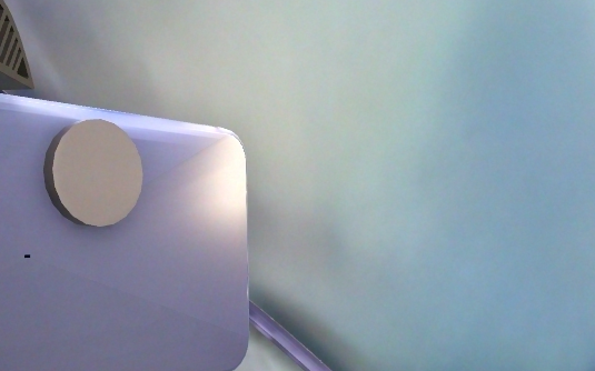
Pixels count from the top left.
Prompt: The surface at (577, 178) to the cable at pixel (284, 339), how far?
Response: I'd say 0.124 m.

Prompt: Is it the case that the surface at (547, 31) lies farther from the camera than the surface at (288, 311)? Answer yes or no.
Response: No

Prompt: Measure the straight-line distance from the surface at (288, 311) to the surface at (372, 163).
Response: I get 0.070 m.

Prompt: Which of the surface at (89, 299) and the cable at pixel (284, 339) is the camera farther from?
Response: That would be the cable at pixel (284, 339).

